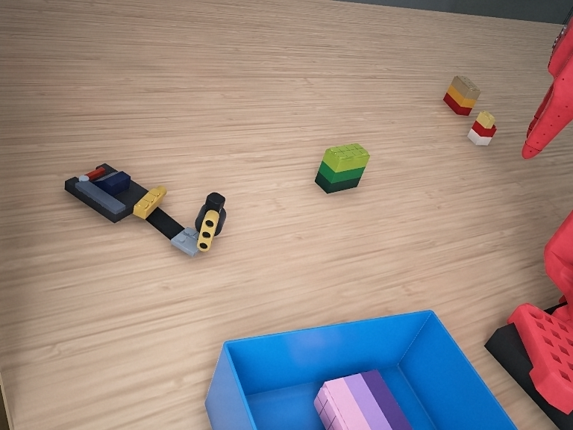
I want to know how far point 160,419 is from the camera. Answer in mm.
226mm
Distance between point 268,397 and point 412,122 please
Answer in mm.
362mm
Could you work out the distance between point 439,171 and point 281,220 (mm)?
182mm
